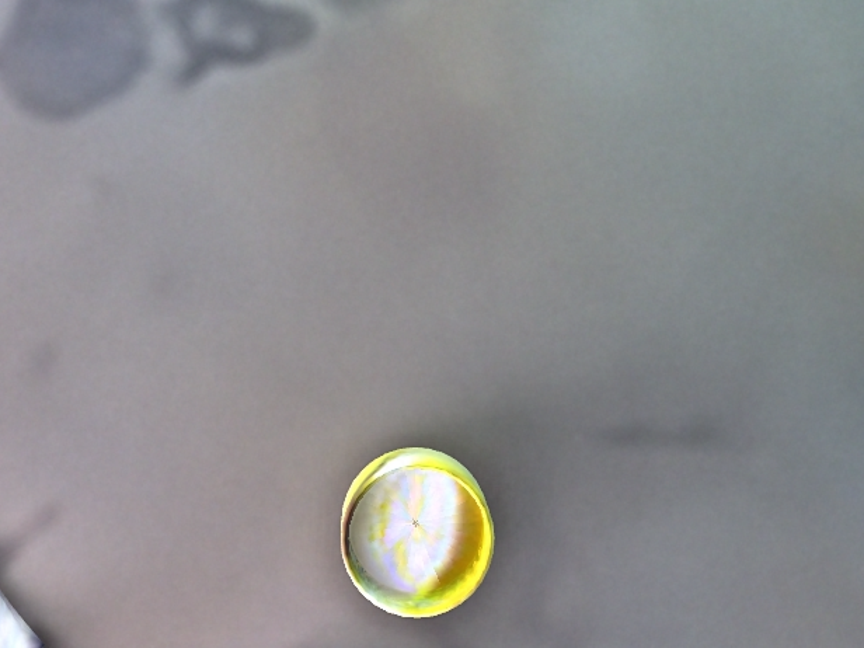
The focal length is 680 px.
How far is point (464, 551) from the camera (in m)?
0.18
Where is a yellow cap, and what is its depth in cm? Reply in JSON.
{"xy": [422, 560], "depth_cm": 17.8}
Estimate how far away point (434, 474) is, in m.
0.18
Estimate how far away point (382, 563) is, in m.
0.18
